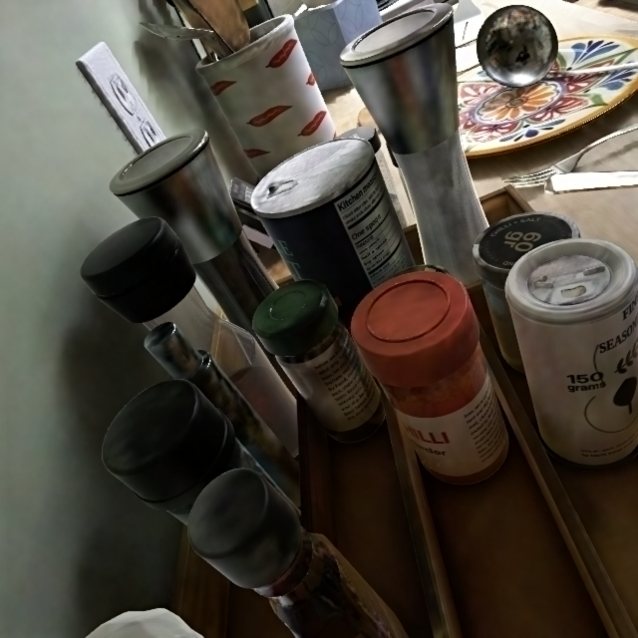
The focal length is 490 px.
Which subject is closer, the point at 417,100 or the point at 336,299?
the point at 417,100

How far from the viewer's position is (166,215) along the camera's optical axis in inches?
11.11

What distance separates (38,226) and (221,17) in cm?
44.4

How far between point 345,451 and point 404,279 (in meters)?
0.14

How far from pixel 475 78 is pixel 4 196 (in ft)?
2.00

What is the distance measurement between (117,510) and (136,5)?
1.742ft

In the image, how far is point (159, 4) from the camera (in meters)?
0.61

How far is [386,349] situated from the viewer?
8.22 inches

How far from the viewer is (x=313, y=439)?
30.6cm

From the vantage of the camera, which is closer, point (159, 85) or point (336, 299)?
point (336, 299)

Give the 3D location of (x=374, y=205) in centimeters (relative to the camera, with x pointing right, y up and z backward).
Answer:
(3.3, 6.8, -29.9)

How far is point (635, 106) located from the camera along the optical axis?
48.6 cm

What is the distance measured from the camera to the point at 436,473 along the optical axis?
0.27 m

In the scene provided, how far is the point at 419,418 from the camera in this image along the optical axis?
0.770 ft

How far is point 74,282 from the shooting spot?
27.6cm

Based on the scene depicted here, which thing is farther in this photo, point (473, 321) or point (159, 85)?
point (159, 85)

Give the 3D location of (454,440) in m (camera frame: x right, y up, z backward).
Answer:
(0.066, -0.059, -0.242)
